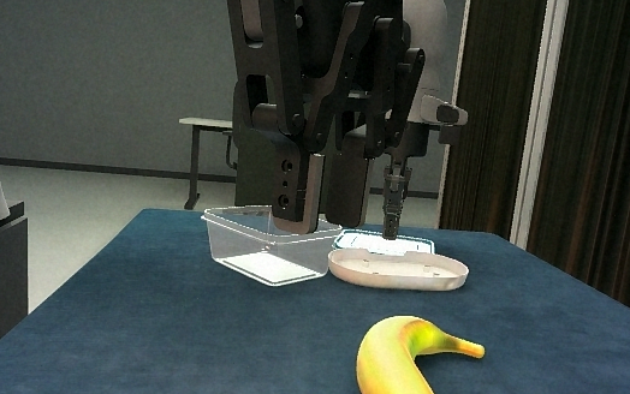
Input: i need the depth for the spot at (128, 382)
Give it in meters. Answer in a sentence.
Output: The spot at (128, 382) sits about 0.33 m away.
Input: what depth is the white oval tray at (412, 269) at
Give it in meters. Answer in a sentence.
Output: The camera is 0.63 m from the white oval tray at (412, 269).
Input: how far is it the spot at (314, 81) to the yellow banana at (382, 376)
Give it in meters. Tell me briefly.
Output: Best guess: 0.17 m.
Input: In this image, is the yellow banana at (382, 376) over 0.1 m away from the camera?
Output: Yes.
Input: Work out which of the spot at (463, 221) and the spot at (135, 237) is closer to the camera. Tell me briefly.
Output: The spot at (135, 237), it seems.
